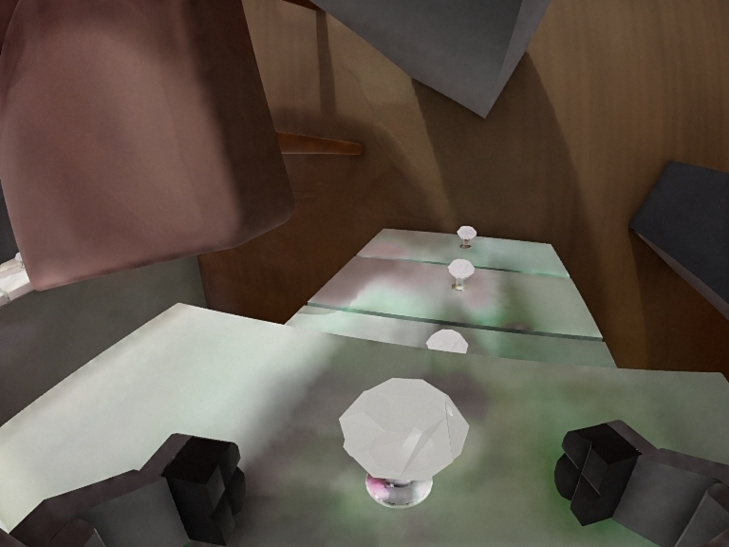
Prompt: From the camera's viewpoint, is point (233, 185) closer in than point (589, 36)? (yes/no)
Response: Yes.

Prompt: Distance of point (495, 426) from the lens in mm?
Response: 94 millimetres.

Prompt: Where along the depth axis is point (158, 394), counting from the camera in mm?
Response: 106 millimetres.

Prompt: How far does the camera sit from point (472, 176) in mm?
Response: 541 millimetres.

Prompt: Estimate depth: point (313, 38). (in mm)
Response: 528 millimetres.

Prompt: Estimate the true distance between point (233, 185) and point (158, 394). (in mm)
Response: 135 millimetres.

Prompt: Depth estimate for point (368, 495), please. (in mm)
Response: 75 millimetres.

